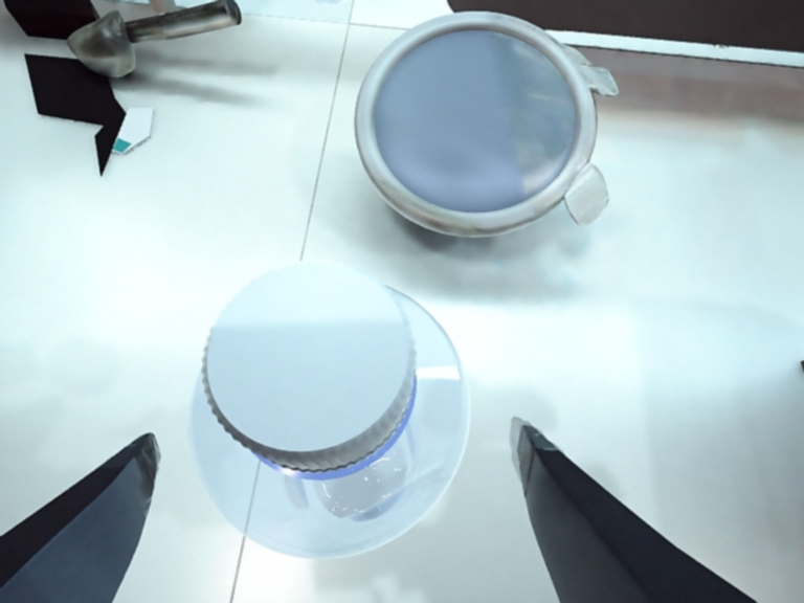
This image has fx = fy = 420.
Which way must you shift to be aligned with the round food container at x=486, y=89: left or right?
From what I can see, right.

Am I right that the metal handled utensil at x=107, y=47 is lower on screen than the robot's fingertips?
No.

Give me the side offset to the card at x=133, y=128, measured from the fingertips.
Maybe 20.3 centimetres left.

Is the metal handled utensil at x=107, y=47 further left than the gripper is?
Yes

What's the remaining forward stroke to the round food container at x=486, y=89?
24.2 centimetres more.

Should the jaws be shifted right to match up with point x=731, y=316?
Yes

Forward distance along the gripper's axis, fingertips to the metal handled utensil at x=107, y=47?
That'd be 36.8 centimetres.

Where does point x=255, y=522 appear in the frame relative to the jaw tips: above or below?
In the frame, point x=255, y=522 is below the jaw tips.

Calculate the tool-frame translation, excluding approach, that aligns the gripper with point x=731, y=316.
The gripper should go 28.6 centimetres right and 8.4 centimetres down.

